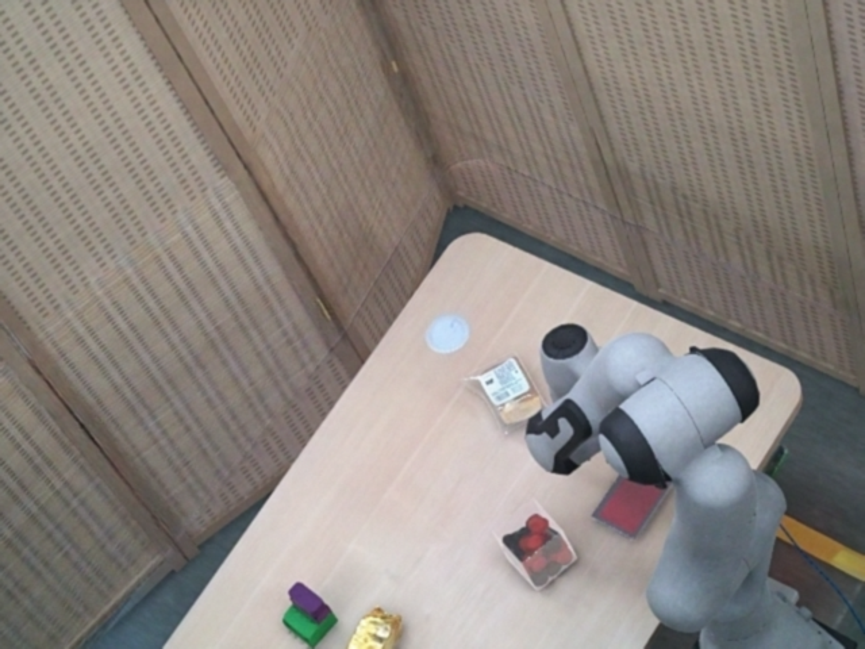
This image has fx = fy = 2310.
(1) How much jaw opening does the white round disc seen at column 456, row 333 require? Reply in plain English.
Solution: My estimate is 0.08 m.
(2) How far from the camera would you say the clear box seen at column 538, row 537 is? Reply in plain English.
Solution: Estimated at 3.56 m.
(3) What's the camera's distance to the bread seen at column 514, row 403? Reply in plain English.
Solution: Around 3.77 m.
